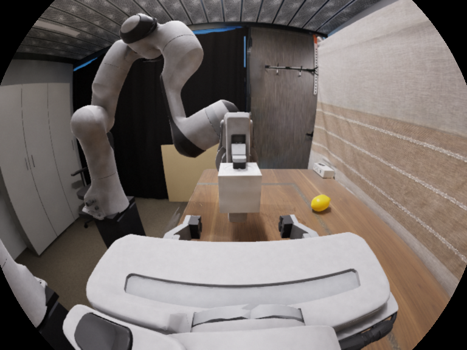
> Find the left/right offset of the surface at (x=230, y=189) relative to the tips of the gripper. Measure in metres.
0.011 m left
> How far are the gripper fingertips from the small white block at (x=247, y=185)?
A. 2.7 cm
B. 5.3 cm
B. 5.3 cm
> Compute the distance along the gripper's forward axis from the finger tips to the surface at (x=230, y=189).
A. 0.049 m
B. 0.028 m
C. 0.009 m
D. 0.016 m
A. 0.049 m
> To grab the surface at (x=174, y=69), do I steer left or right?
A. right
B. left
B. left
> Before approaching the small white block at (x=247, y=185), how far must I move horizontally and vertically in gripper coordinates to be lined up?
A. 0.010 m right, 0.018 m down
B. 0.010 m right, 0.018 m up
B. 0.010 m right, 0.018 m up
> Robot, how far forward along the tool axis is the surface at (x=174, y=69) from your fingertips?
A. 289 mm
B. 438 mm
A. 289 mm
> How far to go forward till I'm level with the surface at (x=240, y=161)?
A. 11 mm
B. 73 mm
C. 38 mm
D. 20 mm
B. 73 mm
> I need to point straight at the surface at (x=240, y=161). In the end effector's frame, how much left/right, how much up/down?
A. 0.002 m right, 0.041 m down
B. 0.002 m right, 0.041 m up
B. 0.002 m right, 0.041 m up
